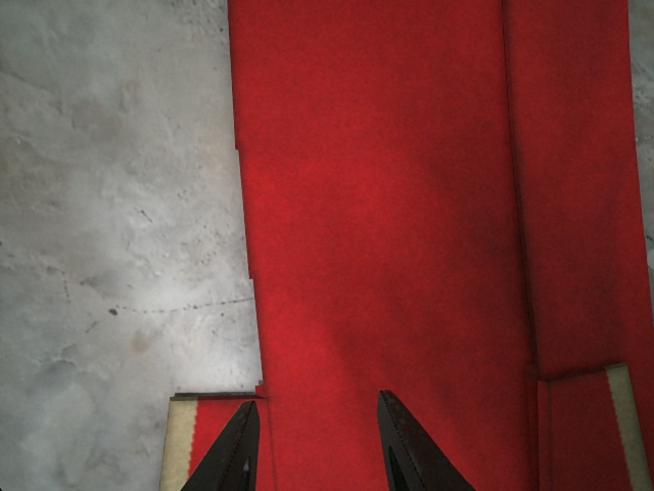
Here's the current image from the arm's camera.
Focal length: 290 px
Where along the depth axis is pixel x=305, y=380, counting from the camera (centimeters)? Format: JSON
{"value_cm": 15.8}
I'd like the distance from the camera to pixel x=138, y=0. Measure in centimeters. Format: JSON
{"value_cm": 15.3}
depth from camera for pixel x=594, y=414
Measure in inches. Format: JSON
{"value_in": 6.6}
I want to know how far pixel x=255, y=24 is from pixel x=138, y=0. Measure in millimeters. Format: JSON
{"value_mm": 63}
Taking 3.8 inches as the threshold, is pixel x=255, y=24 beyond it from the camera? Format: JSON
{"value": true}
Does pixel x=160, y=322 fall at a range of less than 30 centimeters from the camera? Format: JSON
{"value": true}
